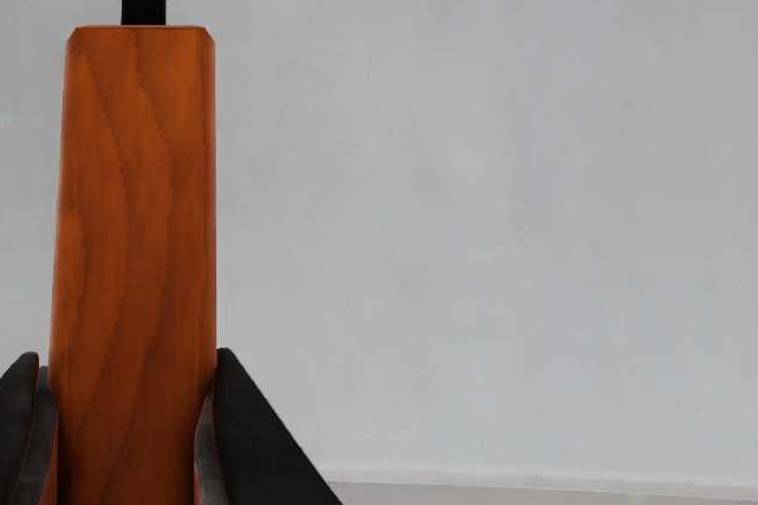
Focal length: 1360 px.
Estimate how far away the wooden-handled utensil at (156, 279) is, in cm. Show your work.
Physical size ≈ 1.4 cm
Edge pixels: (53, 279), (216, 280)
Size in pixels = √((216 − 53)² + (280 − 279)²) = 163 px
Distance = focal length × physical size ÷ size in pixels = 1360 × 1.4 ÷ 163 = 11.7 cm
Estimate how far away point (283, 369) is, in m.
0.219
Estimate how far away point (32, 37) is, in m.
0.219
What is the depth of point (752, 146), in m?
0.222
